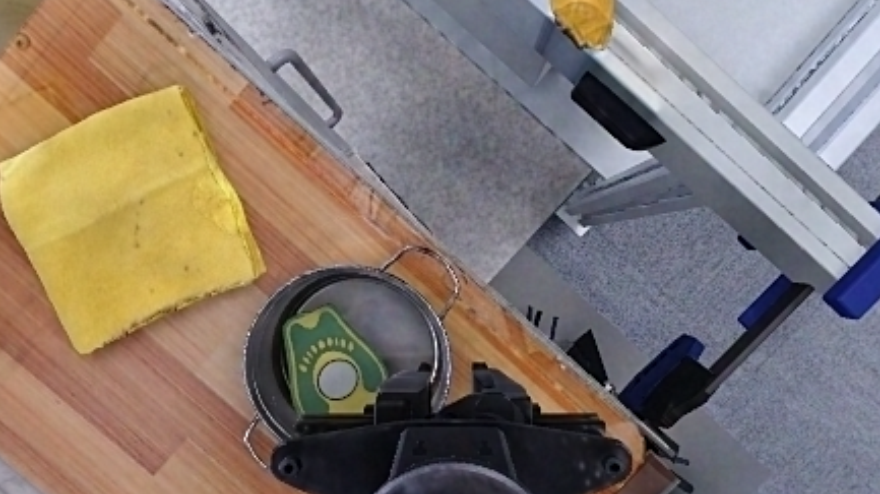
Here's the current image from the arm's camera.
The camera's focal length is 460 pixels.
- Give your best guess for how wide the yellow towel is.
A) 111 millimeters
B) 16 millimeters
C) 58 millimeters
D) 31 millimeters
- A
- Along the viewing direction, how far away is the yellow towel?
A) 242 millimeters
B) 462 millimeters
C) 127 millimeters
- A
